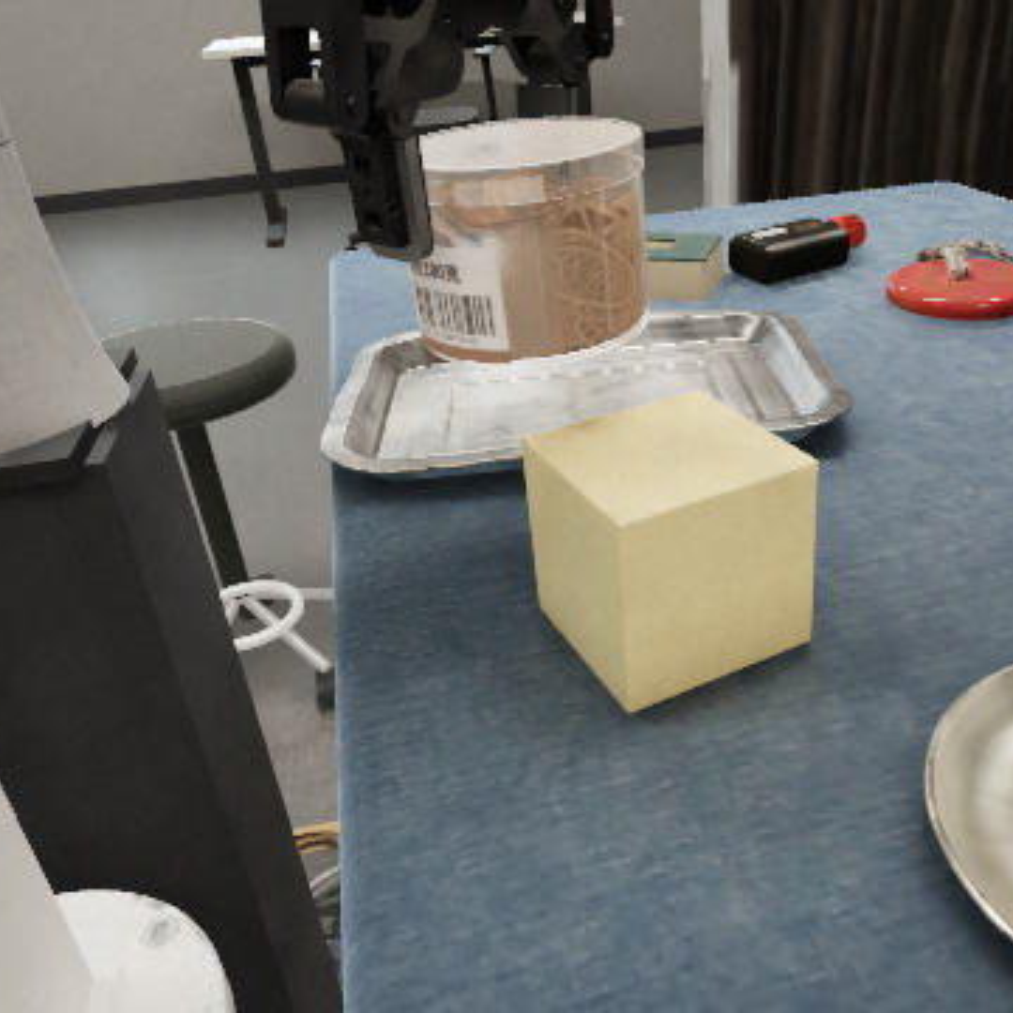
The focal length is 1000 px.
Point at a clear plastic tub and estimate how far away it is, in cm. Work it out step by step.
Pixel: (581, 302)
Edge pixels: (414, 298), (646, 261)
Size in the image = √((646 − 414)² + (298 − 261)²) = 235 px
Real size ≈ 7.8 cm
Depth = focal length × real size ÷ size in the image = 1000 × 7.8 ÷ 235 = 33.2 cm
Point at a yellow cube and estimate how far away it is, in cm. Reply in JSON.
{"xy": [634, 544], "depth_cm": 28.4}
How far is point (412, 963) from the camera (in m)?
0.238
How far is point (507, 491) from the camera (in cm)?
44.8
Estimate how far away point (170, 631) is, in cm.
57.1
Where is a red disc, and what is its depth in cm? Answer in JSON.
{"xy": [946, 291], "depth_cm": 61.6}
